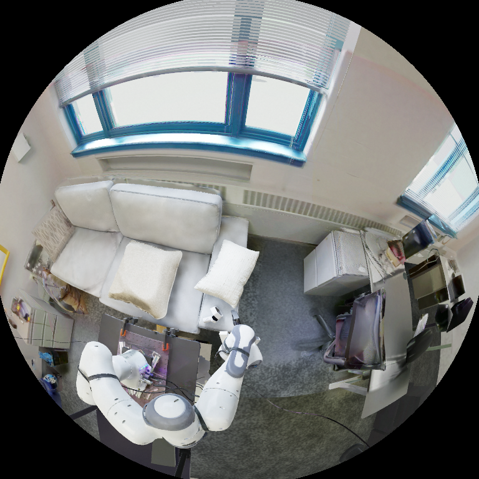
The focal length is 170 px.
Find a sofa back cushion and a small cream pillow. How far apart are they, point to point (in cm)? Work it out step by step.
Sofa back cushion: at (196, 221), depth ~ 111.6 cm
Small cream pillow: at (225, 287), depth ~ 98.5 cm
Offset in the image plane ~ 45.8 cm
Depth offset = 111.6 - 98.5 = 13.1 cm
Straight-line distance = sqrt(offset in the image plane**2 + depth offset**2) = sqrt(45.8**2 + 13.1**2) = 47.6 cm
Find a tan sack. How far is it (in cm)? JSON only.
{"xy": [72, 296], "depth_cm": 104.4}
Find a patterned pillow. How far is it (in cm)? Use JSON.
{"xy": [53, 221], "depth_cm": 98.7}
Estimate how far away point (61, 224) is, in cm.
107.1
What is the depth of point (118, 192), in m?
1.022
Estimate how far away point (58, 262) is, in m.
1.030
